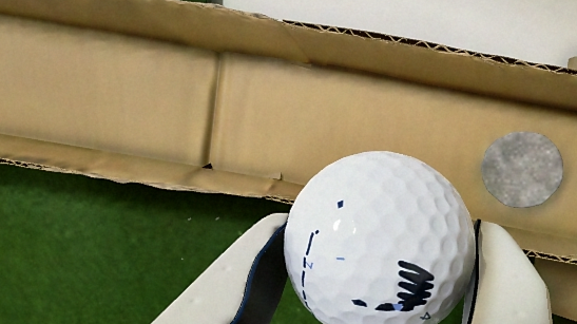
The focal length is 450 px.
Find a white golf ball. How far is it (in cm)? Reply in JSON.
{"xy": [370, 265], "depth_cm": 8.4}
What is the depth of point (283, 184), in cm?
18.3
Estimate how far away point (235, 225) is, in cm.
19.9
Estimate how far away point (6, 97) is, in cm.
19.1
